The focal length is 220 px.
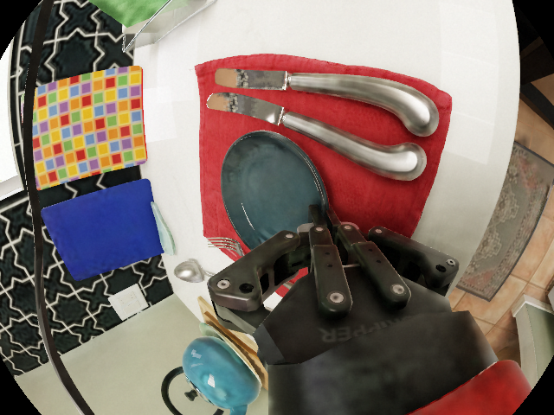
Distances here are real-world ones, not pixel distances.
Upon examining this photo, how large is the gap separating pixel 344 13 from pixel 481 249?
1175 mm

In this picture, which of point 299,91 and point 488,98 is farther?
point 299,91

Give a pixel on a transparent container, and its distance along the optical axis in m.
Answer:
(157, 28), 0.200 m

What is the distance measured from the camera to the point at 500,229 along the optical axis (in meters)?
0.618

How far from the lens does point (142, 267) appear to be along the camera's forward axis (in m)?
0.580

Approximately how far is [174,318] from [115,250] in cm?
31.6

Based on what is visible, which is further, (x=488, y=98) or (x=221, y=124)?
(x=221, y=124)

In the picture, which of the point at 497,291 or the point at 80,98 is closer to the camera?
the point at 80,98

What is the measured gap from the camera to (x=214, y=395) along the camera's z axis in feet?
0.978

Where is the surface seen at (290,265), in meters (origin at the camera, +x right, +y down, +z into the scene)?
(0.008, 0.033, 0.118)

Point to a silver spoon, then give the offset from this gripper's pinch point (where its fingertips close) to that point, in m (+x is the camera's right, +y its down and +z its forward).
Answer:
(196, 272), offset (-0.206, 0.134, 0.259)

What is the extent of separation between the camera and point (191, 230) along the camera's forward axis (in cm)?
37.8

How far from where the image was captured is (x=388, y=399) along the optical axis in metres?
0.024

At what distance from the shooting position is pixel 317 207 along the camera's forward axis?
15.6cm

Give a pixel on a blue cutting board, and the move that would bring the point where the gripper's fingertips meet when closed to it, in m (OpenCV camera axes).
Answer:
(108,220), offset (-0.450, 0.027, 0.253)

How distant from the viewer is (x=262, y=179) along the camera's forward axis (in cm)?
20.8

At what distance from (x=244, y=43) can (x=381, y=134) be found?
0.160 meters

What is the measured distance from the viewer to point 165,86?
0.957 feet

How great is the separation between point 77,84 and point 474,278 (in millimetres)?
1658

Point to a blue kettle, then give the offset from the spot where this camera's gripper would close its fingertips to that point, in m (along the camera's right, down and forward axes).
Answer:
(217, 376), offset (-0.146, 0.317, 0.145)

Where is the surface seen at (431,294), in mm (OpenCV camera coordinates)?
(67, 38, 72)

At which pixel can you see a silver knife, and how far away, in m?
[397, 101], 0.103 m
